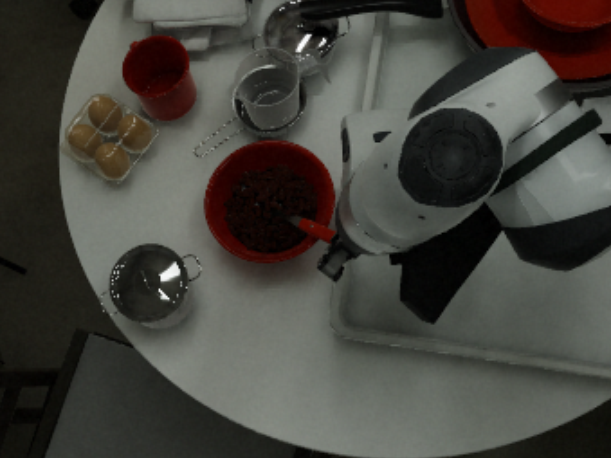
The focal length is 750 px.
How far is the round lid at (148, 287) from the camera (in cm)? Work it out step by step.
Physical size ≈ 10.0 cm
Opposite edges: (148, 243), (148, 322)
Apparent size = 322 − 243 = 79 px
Depth = focal length × physical size ÷ apparent size = 750 × 10.0 ÷ 79 = 94.9 cm
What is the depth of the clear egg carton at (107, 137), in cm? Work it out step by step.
Physical size ≈ 10.3 cm
Opposite edges: (75, 115), (139, 160)
Apparent size = √((139 − 75)² + (160 − 115)²) = 78 px
Depth = focal length × physical size ÷ apparent size = 750 × 10.3 ÷ 78 = 99.0 cm
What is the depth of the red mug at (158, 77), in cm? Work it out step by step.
Physical size ≈ 11.0 cm
Opposite edges: (148, 38), (169, 120)
Apparent size = √((169 − 148)² + (120 − 38)²) = 85 px
Depth = focal length × physical size ÷ apparent size = 750 × 11.0 ÷ 85 = 97.1 cm
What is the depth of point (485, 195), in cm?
51.4
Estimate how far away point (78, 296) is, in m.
1.780
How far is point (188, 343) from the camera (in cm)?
95.9
